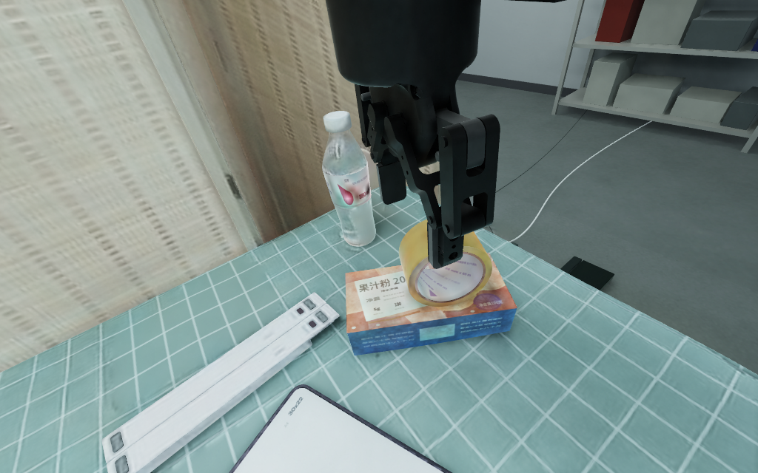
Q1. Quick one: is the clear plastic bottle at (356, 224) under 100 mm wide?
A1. Yes

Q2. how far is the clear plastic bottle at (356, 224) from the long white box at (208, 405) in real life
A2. They're about 302 mm apart.

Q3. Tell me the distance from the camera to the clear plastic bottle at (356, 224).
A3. Roughly 517 mm from the viewpoint.

